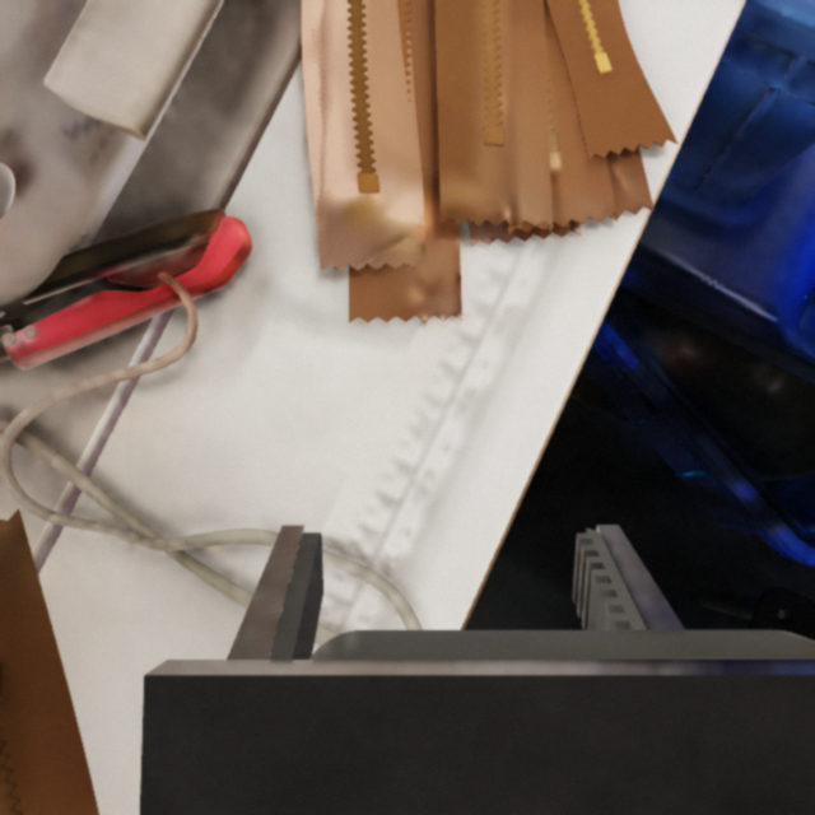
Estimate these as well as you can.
The red thread snips at pixel [136, 259] is located 13.9 cm from the end effector's fingertips.
Along the tool axis, the grey cord at pixel [47, 401] sits beyond the tool tip by 9.2 cm.
Measured against the claw, the grey cord at pixel [47, 401] lies left.
The TCP must translate sideways to align with the point at [372, 134], by 1.7 cm left.
You point straight at the point at [184, 250] after moving 7.0 cm left and 3.7 cm up.
The gripper, to aim squarely at the point at [732, 204], must move in the image up.
To bring the tool in line with the brown zipper at pixel [581, 28], nudge it right.
